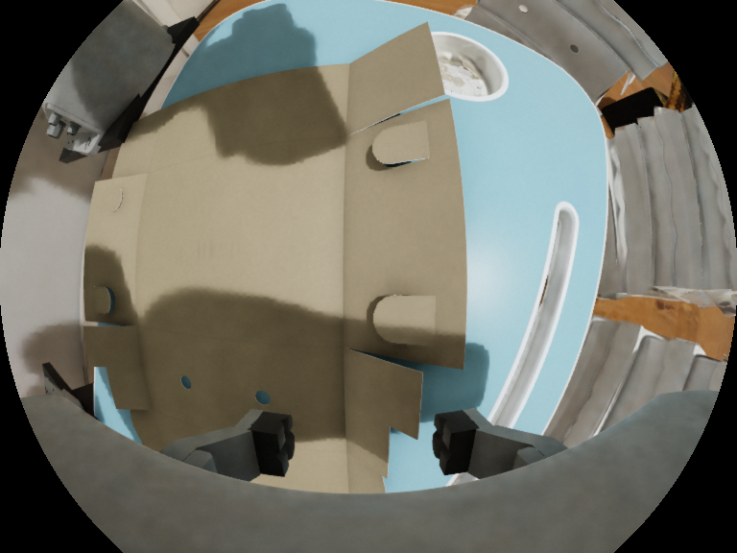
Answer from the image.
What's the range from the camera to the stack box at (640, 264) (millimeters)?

156

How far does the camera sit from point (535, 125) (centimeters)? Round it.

13

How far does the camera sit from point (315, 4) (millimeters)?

134

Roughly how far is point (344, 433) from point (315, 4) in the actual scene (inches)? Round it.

13

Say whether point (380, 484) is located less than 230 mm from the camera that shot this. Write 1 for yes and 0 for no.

1

